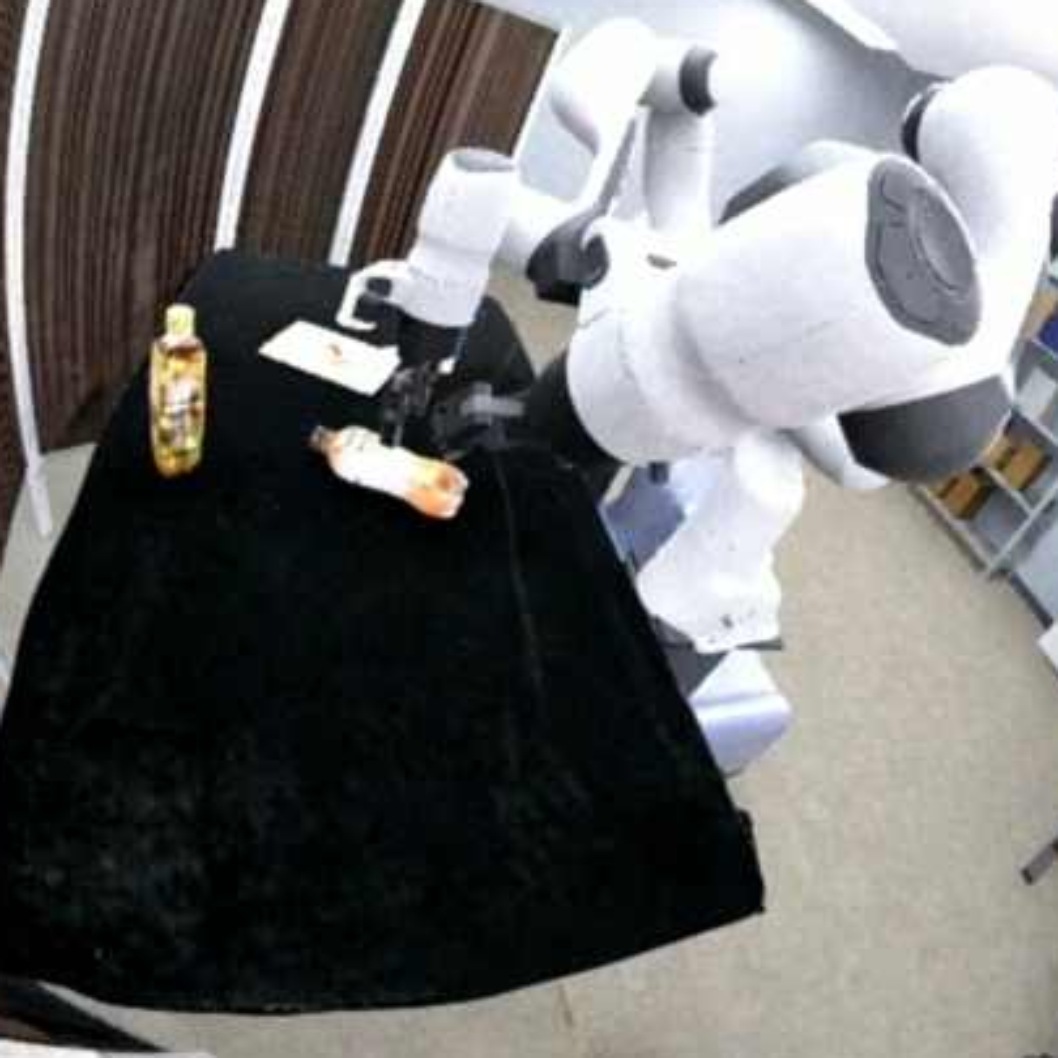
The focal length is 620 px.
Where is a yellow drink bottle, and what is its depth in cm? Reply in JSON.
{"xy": [171, 356], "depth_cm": 56.1}
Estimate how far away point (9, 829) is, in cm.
29.3
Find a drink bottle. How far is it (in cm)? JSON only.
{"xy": [440, 492], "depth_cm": 73.6}
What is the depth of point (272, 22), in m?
0.942
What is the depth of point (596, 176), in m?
0.633
